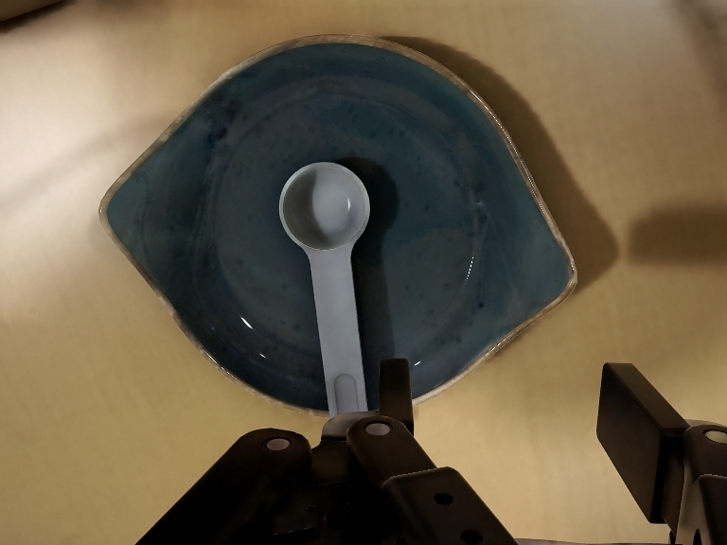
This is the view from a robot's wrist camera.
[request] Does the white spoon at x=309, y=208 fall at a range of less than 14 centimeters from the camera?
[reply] No.
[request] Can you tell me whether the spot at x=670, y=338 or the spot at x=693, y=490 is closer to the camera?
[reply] The spot at x=693, y=490 is closer to the camera.
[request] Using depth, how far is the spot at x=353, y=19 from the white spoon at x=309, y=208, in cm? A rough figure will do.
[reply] Close to 9 centimeters.
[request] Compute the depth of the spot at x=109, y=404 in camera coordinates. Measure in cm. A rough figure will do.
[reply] I'd say 36 centimeters.
